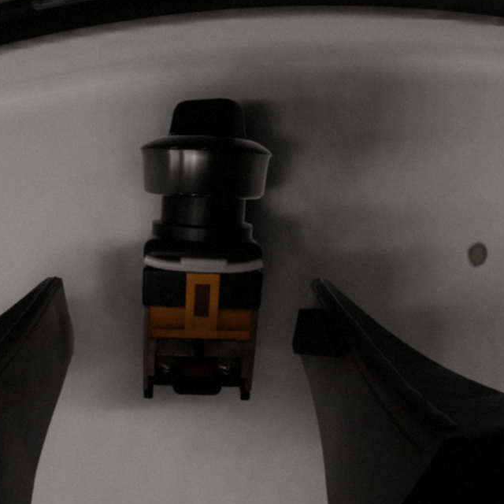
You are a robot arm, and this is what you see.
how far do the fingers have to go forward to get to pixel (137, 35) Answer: 42 mm
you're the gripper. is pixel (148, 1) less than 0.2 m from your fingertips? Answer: yes
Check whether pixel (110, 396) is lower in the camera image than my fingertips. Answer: yes
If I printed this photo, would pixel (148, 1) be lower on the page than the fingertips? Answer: no
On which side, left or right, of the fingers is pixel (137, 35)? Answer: left
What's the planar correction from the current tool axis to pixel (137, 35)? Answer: left by 15 mm, up by 66 mm
